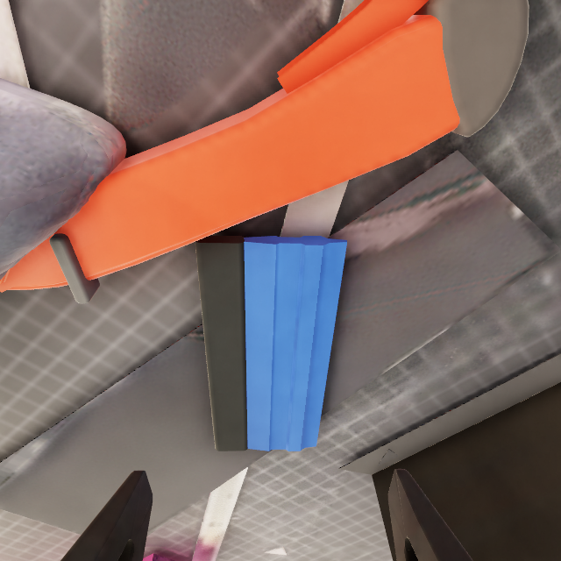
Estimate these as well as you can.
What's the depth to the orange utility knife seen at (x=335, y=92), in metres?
0.078m

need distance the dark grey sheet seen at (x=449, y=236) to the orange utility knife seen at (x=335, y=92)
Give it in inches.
2.3in

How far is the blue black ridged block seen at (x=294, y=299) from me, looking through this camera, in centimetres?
11.9cm

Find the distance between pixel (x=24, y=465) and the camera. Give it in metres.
0.173m

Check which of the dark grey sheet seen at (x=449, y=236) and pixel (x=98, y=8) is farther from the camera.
The dark grey sheet seen at (x=449, y=236)

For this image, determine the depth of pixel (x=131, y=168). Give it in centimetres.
8.8cm

